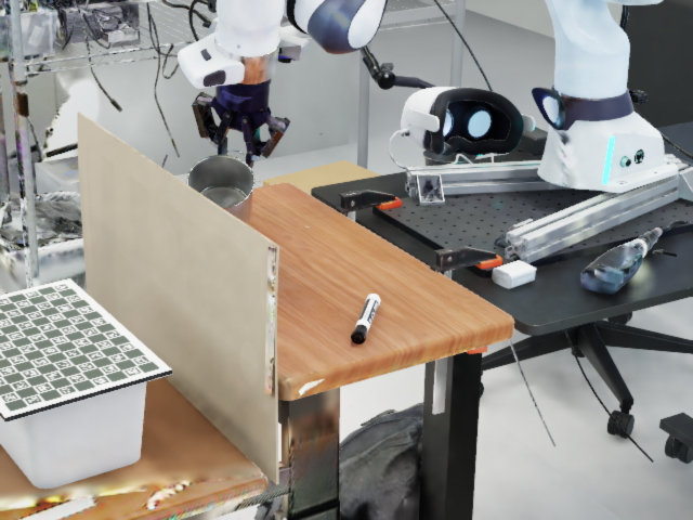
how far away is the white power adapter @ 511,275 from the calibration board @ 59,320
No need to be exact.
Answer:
Approx. 2 feet.
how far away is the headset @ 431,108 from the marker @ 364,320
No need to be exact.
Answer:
Approx. 2 feet.
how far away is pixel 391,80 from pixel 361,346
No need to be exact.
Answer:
Approx. 3 feet.
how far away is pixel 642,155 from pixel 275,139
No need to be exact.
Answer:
Approx. 2 feet.
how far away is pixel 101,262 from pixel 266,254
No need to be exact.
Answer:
Approx. 2 feet.
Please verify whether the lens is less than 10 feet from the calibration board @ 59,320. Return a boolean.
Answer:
True
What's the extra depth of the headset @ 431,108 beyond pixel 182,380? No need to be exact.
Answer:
Approx. 1 foot.
